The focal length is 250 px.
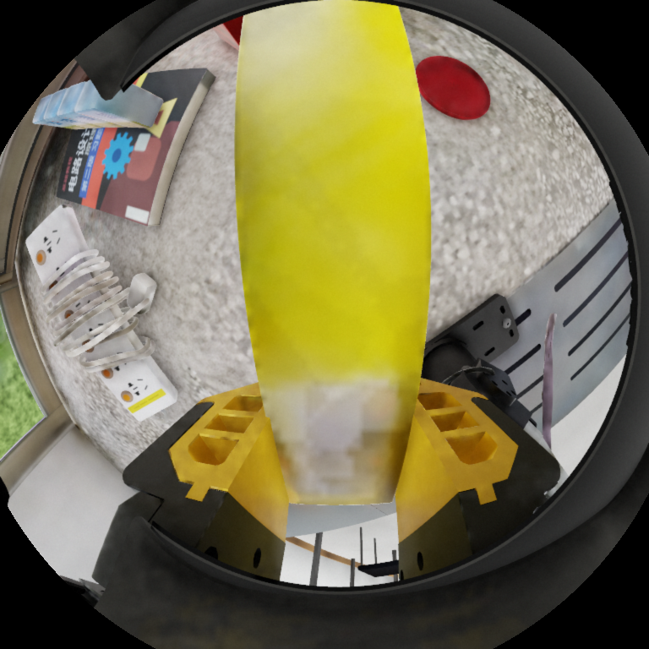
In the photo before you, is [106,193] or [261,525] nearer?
[261,525]

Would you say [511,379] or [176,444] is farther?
[511,379]

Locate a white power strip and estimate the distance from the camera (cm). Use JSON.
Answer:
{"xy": [59, 256], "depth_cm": 17.1}

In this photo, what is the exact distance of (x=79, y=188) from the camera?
7.74 inches

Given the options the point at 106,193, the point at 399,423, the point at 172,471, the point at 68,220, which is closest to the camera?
the point at 172,471

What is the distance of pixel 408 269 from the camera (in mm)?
48

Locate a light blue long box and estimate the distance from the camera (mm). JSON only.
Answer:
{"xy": [144, 104], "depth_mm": 138}

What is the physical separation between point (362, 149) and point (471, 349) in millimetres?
268

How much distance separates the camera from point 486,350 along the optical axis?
0.25 meters

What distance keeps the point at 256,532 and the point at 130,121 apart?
0.33 meters

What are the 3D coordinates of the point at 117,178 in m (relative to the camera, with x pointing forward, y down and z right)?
(0.194, -0.176, -0.249)

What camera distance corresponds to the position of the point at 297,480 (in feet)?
0.23

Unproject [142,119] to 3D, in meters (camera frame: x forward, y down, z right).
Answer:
(0.150, -0.214, -0.190)

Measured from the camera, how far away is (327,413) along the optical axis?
0.199ft

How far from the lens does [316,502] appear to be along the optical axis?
0.250ft

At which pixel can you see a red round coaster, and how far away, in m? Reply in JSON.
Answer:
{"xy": [452, 95], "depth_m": 0.156}

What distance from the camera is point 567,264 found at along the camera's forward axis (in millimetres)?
207

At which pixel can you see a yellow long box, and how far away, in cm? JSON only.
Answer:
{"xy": [347, 225], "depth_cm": 4.5}

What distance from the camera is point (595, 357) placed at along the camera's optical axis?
0.798 feet

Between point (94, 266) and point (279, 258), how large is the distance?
295 millimetres

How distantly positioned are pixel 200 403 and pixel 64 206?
32.4 cm
